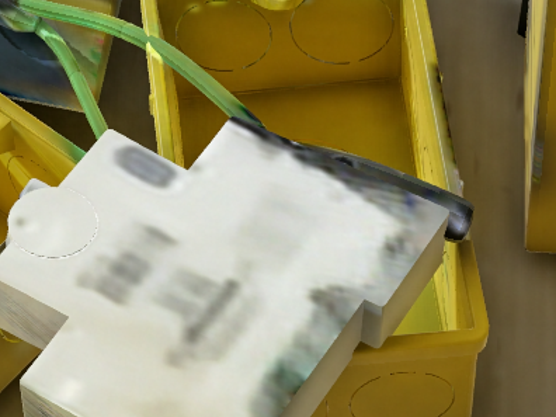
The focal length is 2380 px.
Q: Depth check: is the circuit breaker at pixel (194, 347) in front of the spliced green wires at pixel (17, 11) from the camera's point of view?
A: yep
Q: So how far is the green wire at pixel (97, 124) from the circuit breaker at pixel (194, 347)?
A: approx. 7.7 centimetres
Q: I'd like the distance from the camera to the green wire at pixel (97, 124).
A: approx. 50.3 centimetres
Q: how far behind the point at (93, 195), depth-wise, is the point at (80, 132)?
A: approx. 8.3 centimetres
